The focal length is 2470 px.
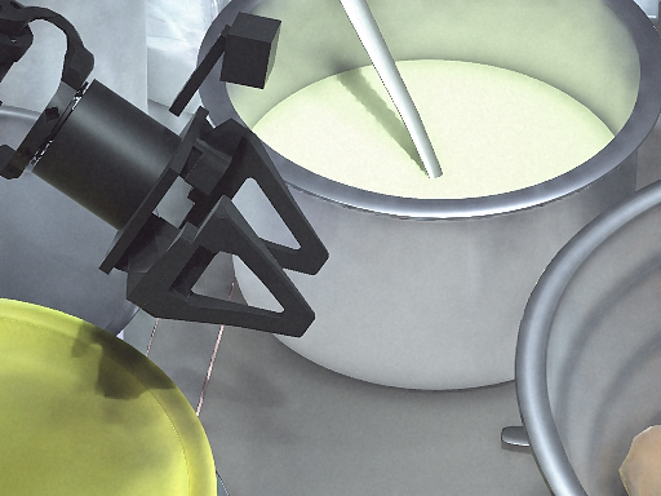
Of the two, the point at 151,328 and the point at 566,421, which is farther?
the point at 151,328

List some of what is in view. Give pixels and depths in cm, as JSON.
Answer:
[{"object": "utensil", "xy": [372, 43], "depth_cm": 150.2}]

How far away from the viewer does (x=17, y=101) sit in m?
1.498

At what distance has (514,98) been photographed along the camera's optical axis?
155.0 centimetres

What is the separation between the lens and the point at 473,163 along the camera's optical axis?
150.2 cm

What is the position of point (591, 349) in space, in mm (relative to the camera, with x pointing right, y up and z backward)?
(122, -47, -1156)

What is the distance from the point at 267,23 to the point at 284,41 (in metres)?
0.296

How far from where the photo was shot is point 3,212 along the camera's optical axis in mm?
1424

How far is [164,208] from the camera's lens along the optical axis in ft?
5.138

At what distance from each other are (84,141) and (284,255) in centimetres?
14.2

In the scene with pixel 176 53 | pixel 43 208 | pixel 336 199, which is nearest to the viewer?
pixel 336 199

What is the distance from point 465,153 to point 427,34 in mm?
100

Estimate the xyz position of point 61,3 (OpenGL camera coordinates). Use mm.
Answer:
(-159, 144, -1455)

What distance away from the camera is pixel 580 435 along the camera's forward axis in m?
1.129

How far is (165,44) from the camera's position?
1.634m

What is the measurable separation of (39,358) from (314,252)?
154 millimetres

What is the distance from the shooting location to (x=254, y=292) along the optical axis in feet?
4.822

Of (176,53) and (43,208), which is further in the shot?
(176,53)
